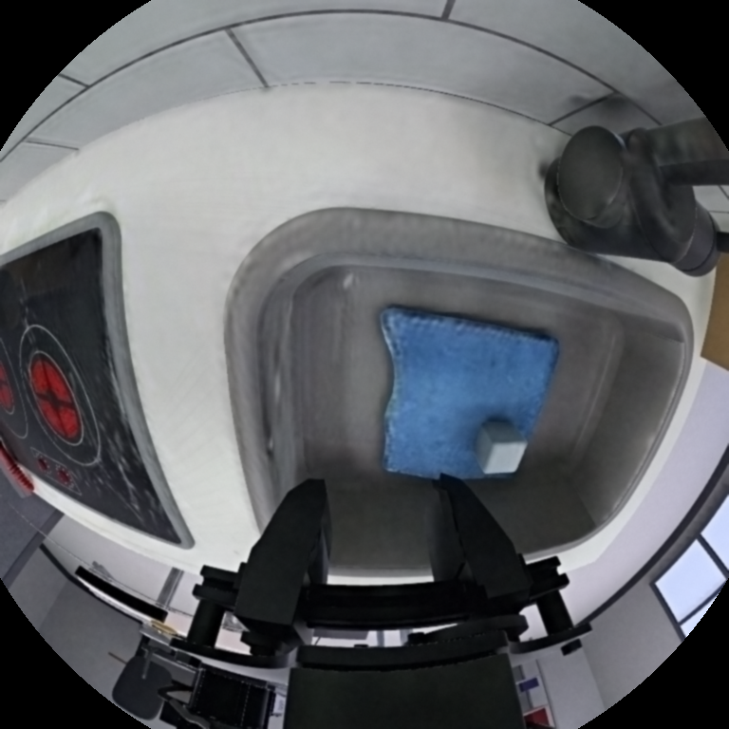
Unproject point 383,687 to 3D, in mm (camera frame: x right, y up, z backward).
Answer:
(2, -37, -18)

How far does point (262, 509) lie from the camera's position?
11.7cm

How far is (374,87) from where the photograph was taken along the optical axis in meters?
0.063

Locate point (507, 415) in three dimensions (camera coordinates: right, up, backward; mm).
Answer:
(93, -33, -172)

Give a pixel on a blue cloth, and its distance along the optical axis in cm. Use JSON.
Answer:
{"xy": [456, 369], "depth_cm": 16.1}

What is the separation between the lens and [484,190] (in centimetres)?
7.6

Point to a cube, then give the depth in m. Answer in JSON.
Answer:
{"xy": [495, 444], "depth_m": 0.151}

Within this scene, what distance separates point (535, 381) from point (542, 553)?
0.119m

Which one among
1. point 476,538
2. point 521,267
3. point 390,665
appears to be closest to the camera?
point 390,665

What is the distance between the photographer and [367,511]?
175 mm

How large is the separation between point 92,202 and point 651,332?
0.981 feet

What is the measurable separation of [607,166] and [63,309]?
0.205 metres

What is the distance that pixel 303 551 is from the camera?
0.060 metres

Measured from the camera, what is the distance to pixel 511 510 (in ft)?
0.571

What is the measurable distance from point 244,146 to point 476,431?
0.191m

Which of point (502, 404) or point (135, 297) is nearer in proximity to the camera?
point (135, 297)

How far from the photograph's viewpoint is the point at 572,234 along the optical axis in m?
0.072

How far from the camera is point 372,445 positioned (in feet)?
0.612

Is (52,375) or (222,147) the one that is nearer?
(222,147)
